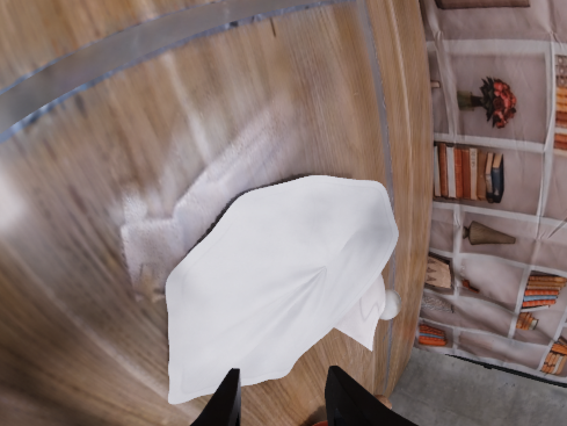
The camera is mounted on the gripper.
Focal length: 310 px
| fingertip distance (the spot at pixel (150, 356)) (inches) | 4.1 |
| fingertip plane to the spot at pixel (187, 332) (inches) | 3.0 |
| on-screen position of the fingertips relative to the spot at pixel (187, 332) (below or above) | below |
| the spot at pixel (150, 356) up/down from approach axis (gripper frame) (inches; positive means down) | 1.8 |
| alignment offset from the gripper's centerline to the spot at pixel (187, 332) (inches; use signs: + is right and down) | [-2.0, 1.5] |
